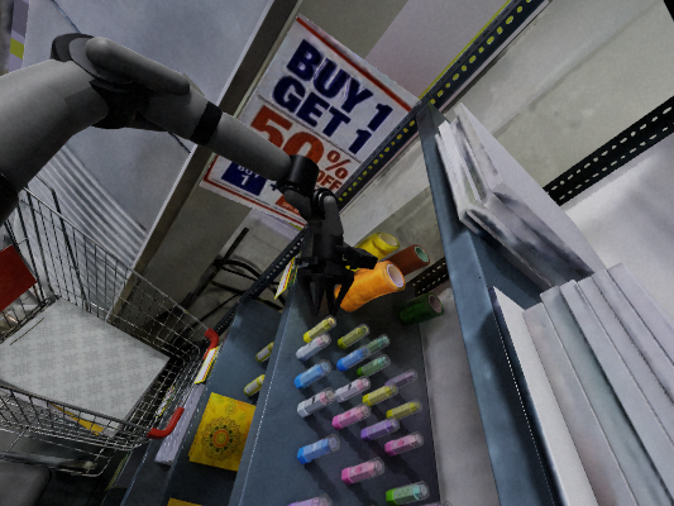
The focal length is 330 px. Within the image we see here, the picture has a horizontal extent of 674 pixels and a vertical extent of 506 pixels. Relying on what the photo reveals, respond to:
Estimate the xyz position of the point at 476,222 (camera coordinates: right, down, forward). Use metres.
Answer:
(0.138, -0.031, 0.318)

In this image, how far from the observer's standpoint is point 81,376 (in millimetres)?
1015

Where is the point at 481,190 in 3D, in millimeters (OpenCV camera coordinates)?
(147, -63, 326)

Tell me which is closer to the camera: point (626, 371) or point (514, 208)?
point (626, 371)

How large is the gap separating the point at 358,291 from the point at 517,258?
0.38 metres

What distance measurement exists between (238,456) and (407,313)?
0.51 metres

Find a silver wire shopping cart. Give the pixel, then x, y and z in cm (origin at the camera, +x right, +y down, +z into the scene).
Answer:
[0, 277], at (-84.7, 6.2, 89.8)

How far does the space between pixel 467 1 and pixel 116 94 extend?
76.45 inches

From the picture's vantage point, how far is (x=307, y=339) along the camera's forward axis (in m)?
0.61

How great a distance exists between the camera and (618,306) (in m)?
0.20

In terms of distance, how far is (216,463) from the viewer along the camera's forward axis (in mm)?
752

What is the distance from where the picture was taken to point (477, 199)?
0.31 metres

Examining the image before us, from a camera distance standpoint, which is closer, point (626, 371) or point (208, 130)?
point (626, 371)

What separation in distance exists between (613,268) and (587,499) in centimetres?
14.3

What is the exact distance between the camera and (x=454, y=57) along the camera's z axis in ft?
6.10

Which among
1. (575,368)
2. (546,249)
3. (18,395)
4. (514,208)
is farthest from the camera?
(18,395)

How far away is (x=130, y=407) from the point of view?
1034 mm

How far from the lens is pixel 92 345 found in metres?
1.07
